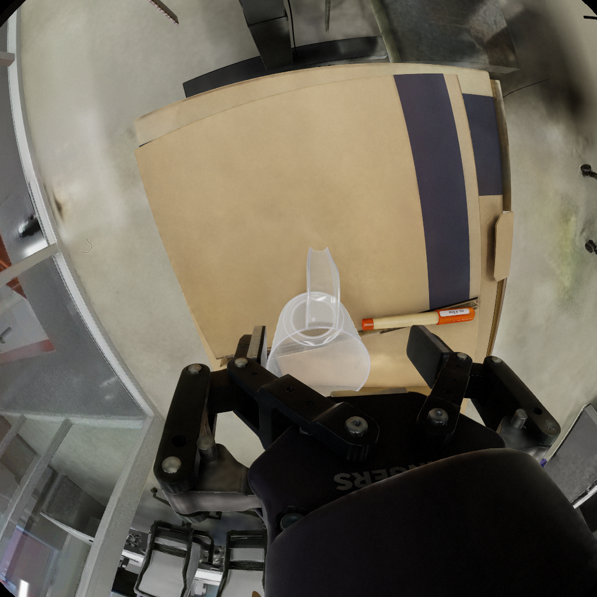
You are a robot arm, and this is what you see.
| sideways and up-down TCP shift to point column 455, row 88 | Right: 126 millimeters, then up: 200 millimeters |
| sideways and up-down TCP shift to point column 440, row 330 | Right: 145 millimeters, then down: 58 millimeters |
| point column 440, row 330 z distance from camera | 298 millimeters |
